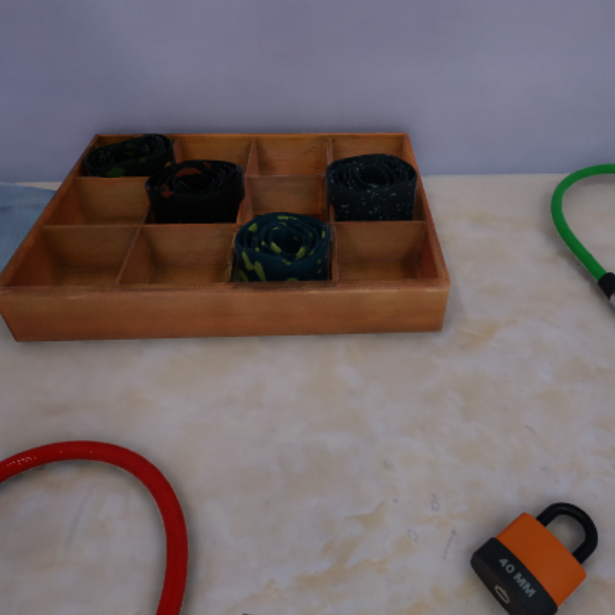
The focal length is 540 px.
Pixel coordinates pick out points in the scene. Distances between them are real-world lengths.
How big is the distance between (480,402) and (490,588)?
0.13m

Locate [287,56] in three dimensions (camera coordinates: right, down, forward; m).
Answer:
(-0.021, -0.264, 0.557)

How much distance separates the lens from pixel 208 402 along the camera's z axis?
413 mm

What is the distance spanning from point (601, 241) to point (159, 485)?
46.7 cm

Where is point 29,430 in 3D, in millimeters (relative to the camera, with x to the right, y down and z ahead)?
(-192, 84, 403)

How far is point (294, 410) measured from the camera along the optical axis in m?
0.40

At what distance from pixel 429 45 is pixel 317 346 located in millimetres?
343

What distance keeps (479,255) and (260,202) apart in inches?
9.05

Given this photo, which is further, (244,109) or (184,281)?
(244,109)

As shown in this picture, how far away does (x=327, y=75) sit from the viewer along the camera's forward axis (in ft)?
1.87

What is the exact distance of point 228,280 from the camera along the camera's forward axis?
431 mm

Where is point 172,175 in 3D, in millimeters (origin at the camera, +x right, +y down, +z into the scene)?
(-126, -126, 517)

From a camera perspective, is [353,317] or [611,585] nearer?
[611,585]

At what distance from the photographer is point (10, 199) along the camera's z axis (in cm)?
57.2

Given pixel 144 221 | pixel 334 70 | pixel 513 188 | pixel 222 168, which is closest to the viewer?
pixel 144 221

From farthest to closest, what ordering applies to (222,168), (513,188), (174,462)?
(513,188), (222,168), (174,462)

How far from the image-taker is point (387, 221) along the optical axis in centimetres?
48.1

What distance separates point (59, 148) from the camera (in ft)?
2.09

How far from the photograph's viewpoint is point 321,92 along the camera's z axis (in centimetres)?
58.3

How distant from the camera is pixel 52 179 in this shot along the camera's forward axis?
0.67 meters

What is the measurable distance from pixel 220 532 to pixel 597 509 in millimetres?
235

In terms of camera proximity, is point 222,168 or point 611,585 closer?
point 611,585

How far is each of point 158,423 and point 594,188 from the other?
0.54m
